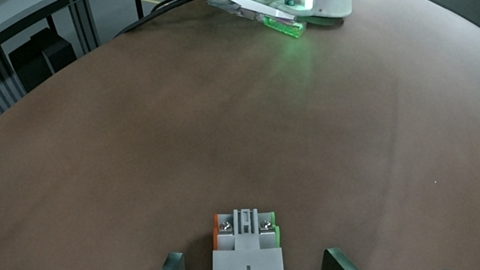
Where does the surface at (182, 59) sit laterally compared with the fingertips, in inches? Should be 2.6 inches to the left.
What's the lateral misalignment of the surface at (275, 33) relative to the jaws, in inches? 1.9 inches to the right or so.
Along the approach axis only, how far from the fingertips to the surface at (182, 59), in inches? It's 5.8 inches.
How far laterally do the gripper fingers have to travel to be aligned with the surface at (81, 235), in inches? I'd say 4.2 inches to the left.
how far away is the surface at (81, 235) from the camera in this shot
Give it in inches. It's about 4.5 inches away.
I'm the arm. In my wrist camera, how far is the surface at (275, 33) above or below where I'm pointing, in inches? Should be 7.7 inches up.
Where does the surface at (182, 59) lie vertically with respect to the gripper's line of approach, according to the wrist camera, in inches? It's 5.7 inches up.
